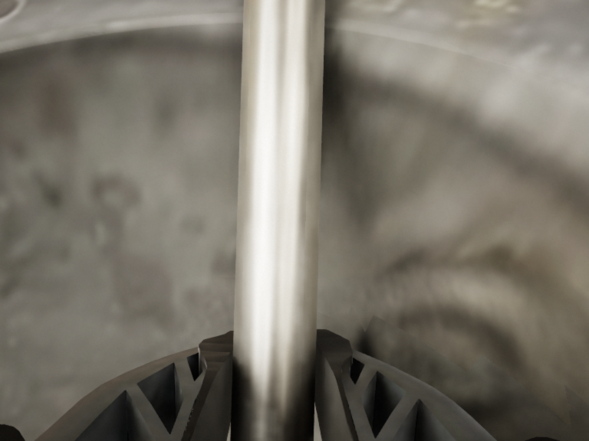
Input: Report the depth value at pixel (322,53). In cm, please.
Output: 9.7 centimetres
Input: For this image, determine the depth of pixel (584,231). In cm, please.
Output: 9.1 centimetres
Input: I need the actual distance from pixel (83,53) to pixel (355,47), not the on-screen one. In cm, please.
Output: 7.0 centimetres
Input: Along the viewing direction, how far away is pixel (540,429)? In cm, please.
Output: 10.5 centimetres
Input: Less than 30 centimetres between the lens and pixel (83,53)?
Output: yes
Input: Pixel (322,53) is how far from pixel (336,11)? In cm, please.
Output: 1.5 centimetres
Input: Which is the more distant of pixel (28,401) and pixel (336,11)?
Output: pixel (28,401)
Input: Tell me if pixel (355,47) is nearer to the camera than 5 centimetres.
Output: no
